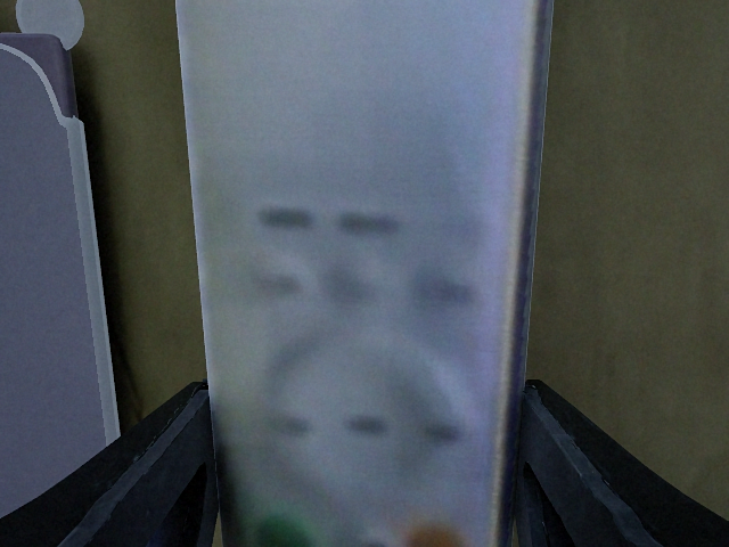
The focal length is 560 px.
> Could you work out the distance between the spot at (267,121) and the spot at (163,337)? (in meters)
0.11m
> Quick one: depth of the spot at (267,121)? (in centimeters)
8cm
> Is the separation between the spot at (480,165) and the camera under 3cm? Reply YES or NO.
NO
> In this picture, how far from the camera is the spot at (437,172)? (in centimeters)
8cm
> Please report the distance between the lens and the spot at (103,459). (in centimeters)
7cm
